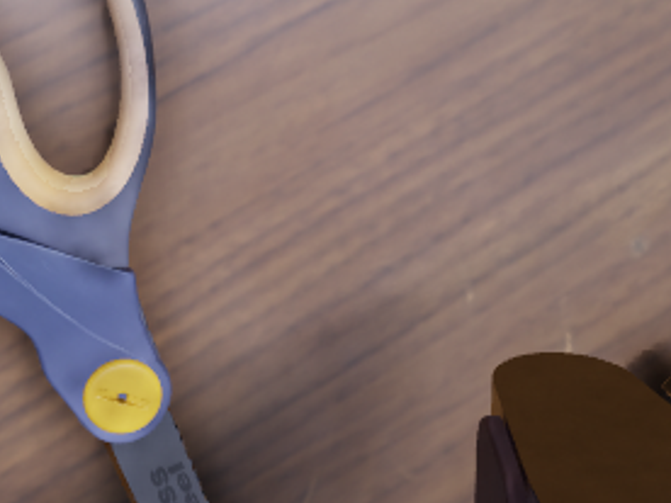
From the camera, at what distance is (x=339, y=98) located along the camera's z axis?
23.3 cm

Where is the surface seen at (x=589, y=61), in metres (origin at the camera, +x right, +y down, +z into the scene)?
(0.054, -0.040, 0.245)

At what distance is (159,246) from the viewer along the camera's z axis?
0.23 m

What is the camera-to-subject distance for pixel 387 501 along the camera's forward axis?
10.41 inches

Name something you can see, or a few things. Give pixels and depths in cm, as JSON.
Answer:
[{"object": "scissors", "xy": [59, 241], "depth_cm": 21.2}]

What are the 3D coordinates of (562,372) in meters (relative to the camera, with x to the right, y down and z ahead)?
(0.033, 0.018, 0.172)

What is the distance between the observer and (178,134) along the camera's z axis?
0.23 meters

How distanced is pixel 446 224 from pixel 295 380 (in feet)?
0.15

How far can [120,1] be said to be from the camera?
0.20 metres

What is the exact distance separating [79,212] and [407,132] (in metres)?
0.07

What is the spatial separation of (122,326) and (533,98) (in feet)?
0.32

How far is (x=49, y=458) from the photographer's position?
0.24 metres

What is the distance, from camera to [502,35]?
238 millimetres

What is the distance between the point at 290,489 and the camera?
0.843ft

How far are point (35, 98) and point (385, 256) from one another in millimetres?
81
